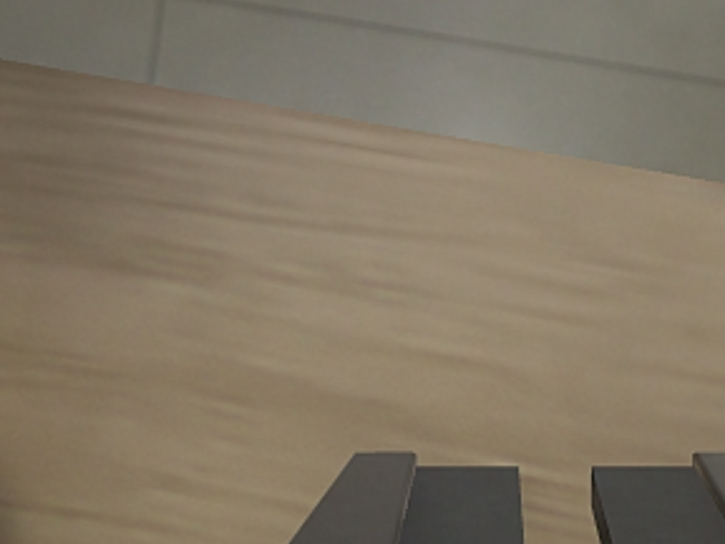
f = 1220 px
<question>Tell me the distance from the camera to the point at column 142, row 273. (in m) Answer in JSON.</question>
<answer>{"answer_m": 0.162}</answer>
<question>Tell me the distance from the camera to the point at column 691, row 41. (in m) Answer in JSON.</question>
<answer>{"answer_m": 0.849}</answer>
<question>Tell me the distance from the camera to the point at column 114, row 499. (in m) Answer in JSON.</question>
<answer>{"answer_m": 0.165}</answer>
<question>Tell me the distance from the camera to the point at column 104, row 280. (in m) Answer in JSON.</question>
<answer>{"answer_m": 0.163}</answer>
<question>Tell me the distance from the camera to the point at column 295, row 139. (in m) Answer in JSON.</question>
<answer>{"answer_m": 0.155}</answer>
<question>Tell me the distance from the camera to the point at column 487, row 525. (in m) Answer in JSON.</question>
<answer>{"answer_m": 0.075}</answer>
